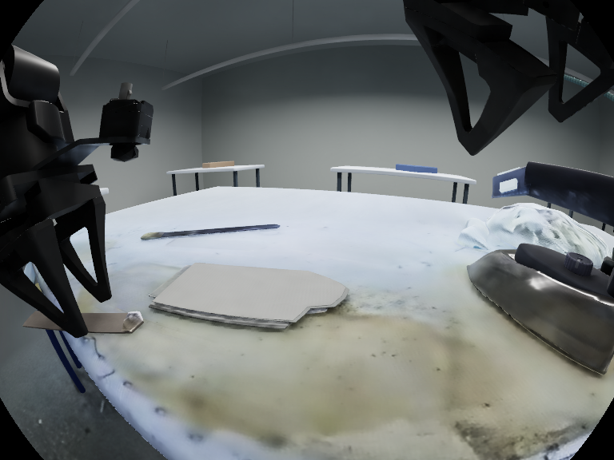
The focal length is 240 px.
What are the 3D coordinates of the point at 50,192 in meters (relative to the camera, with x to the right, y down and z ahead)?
(-0.143, -0.021, 0.079)

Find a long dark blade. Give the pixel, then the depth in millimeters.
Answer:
(152, 235), 316 millimeters

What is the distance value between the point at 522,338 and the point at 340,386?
0.137 meters

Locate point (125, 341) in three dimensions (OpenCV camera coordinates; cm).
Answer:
(-12.2, 7.5, 11.8)

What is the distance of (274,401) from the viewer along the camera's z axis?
95 mm

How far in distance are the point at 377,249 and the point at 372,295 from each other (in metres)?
0.105

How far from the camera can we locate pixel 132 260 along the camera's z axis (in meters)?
0.238

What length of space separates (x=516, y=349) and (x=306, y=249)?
0.775 feet

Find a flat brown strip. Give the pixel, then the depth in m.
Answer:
(109, 321), 0.129 m

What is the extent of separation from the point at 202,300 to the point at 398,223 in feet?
1.107

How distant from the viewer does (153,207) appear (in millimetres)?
552

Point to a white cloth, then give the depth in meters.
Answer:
[474, 237], 0.280 meters

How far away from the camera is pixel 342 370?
0.114 m

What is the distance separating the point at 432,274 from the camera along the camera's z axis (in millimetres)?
217

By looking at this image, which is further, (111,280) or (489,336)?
(111,280)

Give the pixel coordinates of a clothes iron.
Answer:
(556, 287)

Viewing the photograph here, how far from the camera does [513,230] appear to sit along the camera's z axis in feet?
0.923

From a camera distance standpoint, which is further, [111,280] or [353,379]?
[111,280]

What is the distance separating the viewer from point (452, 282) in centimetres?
19.8

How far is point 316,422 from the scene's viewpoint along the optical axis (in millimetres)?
83

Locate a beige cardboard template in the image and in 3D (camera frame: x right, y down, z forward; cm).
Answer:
(270, 296), at (-2.8, 5.1, 17.7)
